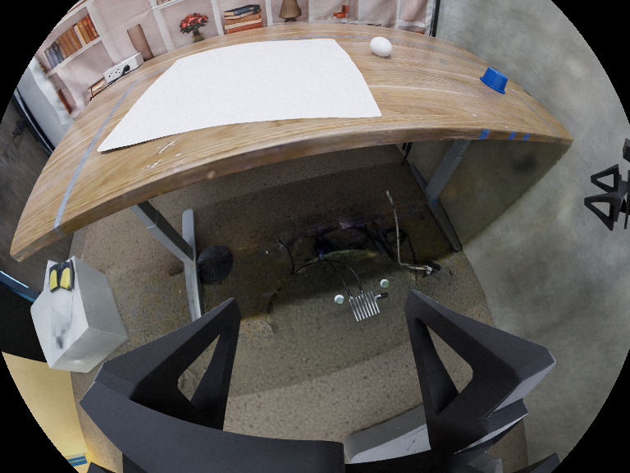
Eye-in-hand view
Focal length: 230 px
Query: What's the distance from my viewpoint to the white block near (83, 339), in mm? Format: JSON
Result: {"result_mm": 581}
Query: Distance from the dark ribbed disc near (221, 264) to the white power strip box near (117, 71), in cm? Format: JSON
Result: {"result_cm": 92.5}
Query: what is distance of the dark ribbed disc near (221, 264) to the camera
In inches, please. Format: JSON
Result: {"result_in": 39.8}
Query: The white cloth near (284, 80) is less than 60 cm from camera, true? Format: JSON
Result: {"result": true}
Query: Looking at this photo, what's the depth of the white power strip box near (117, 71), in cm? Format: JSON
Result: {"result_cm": 42.0}
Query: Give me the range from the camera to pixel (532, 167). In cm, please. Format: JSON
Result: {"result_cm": 58.3}
